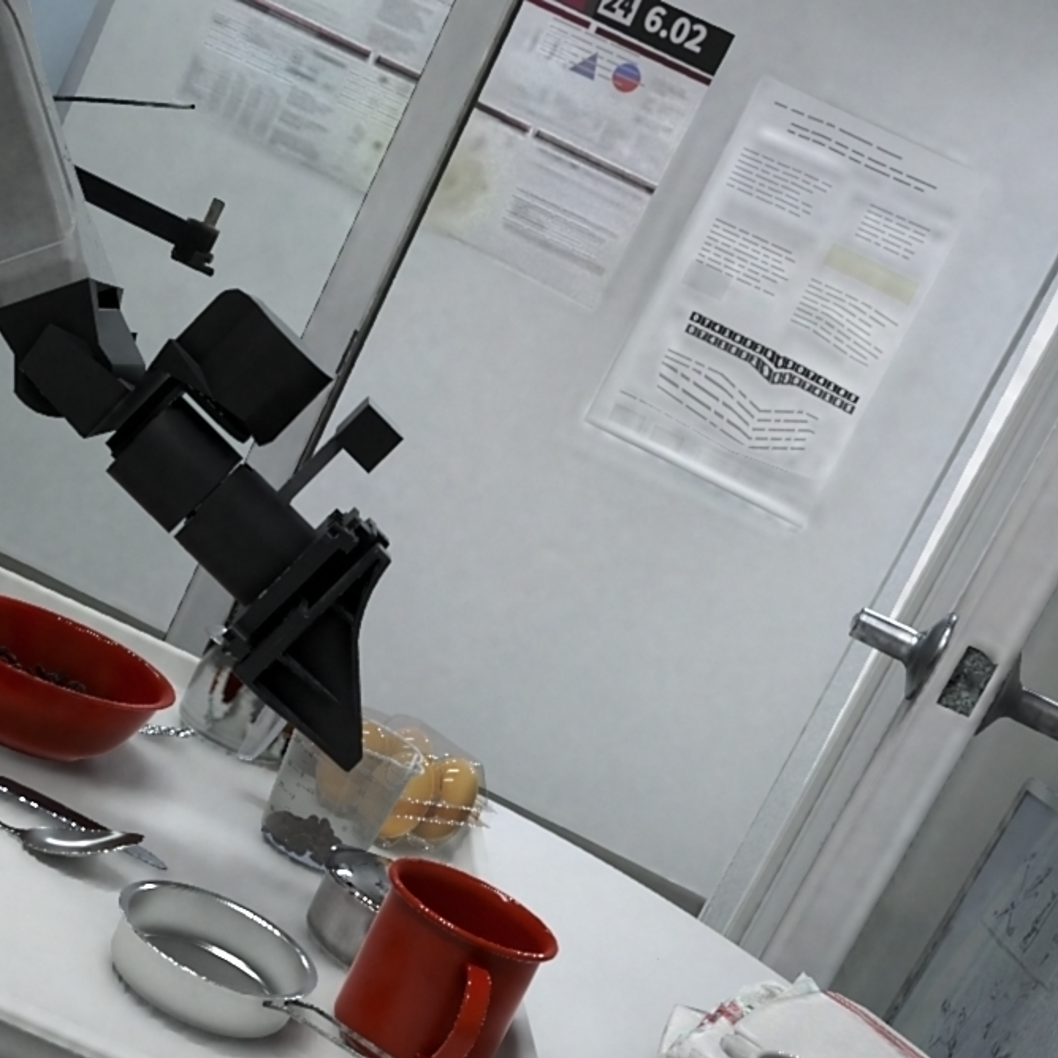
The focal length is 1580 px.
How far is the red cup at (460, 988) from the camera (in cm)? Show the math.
Physical size ~ 8.0 cm
Edges: (367, 932), (512, 1019)
Size in the image = sqrt((512 - 367)**2 + (1019 - 932)**2) = 169 px
Distance = focal length * physical size / size in the image = 1580 * 8.0 / 169 = 74.8 cm
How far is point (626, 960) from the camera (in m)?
1.09
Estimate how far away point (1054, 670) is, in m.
2.01
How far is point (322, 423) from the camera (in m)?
2.34
